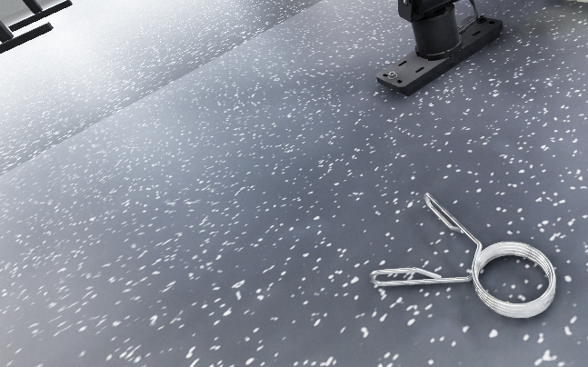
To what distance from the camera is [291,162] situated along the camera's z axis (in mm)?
533

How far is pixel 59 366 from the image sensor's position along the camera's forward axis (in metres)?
0.443

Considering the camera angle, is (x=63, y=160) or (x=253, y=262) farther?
(x=63, y=160)

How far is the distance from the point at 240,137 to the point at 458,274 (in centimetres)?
41.3

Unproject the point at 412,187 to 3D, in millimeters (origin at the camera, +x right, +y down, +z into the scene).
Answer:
(127, 4, 410)

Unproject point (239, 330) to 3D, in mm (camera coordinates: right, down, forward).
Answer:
(-47, 131, 378)

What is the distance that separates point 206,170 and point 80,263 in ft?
0.640

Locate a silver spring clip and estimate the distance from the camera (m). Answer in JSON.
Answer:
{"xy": [505, 308], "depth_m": 0.271}

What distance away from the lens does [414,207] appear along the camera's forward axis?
389 millimetres

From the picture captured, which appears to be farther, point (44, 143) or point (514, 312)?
point (44, 143)

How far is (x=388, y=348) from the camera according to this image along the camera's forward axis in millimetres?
305

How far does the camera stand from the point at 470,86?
49.1 cm

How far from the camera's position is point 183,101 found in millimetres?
843

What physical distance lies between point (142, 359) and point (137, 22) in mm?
1608

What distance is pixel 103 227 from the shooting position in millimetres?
604

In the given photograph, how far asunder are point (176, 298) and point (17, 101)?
1.279 meters

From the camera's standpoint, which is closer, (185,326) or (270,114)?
(185,326)

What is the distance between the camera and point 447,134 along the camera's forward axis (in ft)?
1.456
